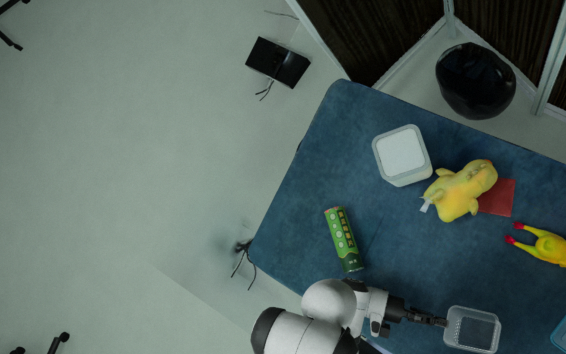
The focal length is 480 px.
viewer distance to pixel (410,31): 6 feet
measured depth of pixel (342,59): 6 feet
the clear plastic container @ (477,332) depth (from camera): 4 feet
the white trash bin @ (411,163) observed depth: 4 feet
the yellow plush toy @ (450,190) z distance from camera: 4 feet
pixel (351,34) depth estimate: 5 feet
